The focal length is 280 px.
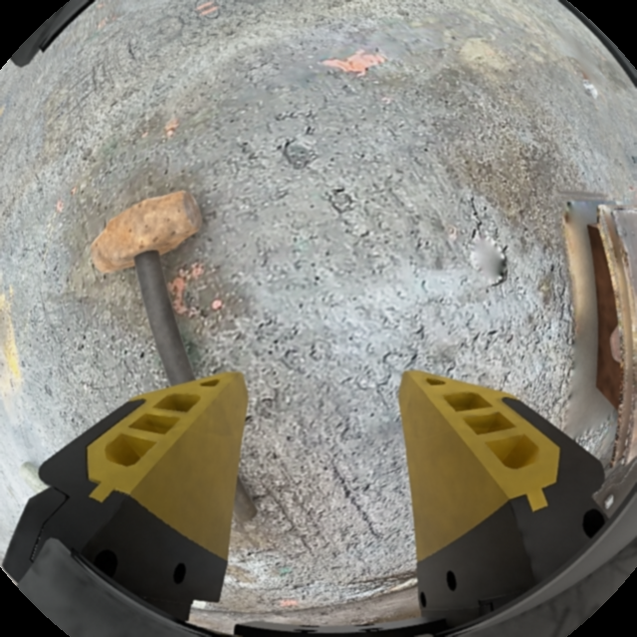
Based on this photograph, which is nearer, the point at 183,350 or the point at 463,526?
the point at 463,526

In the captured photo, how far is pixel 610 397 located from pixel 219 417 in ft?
1.282

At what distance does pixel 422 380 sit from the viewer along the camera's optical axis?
3.09 inches

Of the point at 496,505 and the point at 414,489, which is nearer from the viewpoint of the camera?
the point at 496,505

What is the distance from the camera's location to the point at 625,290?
0.147 m

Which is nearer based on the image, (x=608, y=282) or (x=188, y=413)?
(x=188, y=413)

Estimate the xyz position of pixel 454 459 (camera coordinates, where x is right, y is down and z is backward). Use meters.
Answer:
(0.029, 0.030, -0.050)

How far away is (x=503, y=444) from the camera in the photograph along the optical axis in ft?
0.151

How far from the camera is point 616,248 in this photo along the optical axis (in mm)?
148

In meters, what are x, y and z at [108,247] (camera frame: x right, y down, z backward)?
(-0.168, -0.057, -0.174)

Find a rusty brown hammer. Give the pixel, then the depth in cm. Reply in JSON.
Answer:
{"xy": [134, 234], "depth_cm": 17.2}

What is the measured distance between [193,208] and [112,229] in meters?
0.071

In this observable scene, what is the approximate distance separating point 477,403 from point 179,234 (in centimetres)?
20.9

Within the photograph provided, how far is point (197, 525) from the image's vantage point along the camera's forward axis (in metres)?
0.051

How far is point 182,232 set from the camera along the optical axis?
185 millimetres

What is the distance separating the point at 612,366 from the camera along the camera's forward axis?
0.185 meters

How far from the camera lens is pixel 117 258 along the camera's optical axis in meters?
0.175

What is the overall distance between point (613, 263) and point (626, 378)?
112 millimetres
